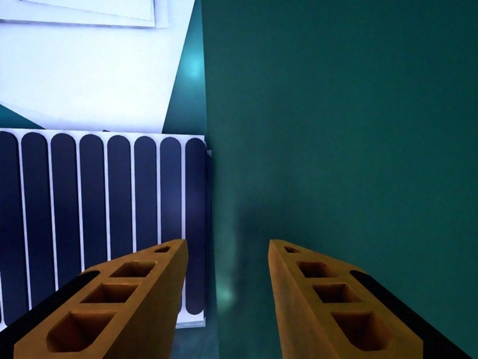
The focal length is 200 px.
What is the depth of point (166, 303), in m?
0.069
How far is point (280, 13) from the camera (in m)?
0.130
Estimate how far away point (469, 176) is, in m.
0.158
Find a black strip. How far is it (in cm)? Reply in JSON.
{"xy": [196, 170], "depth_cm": 12.3}
